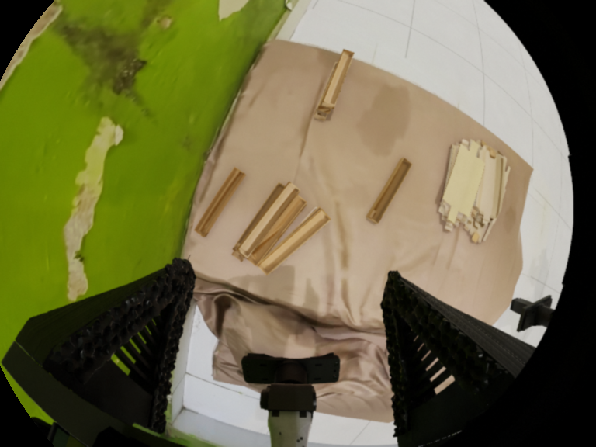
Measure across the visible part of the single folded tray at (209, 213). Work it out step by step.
True span ≈ 13.6 cm
Edge pixels: (198, 234), (240, 170)
Span in the image = √((240 − 198)² + (234 − 170)²) = 77 px
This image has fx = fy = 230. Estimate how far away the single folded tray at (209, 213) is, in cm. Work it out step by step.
Depth = focal length × true span ÷ span in the image = 230 × 13.6 ÷ 77 = 40.6 cm
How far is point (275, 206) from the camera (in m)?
0.360
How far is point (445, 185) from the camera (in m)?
0.387
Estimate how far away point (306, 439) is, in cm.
20.5
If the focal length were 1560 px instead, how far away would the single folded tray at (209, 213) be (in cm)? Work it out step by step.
Depth = focal length × true span ÷ span in the image = 1560 × 13.6 ÷ 77 = 275.5 cm
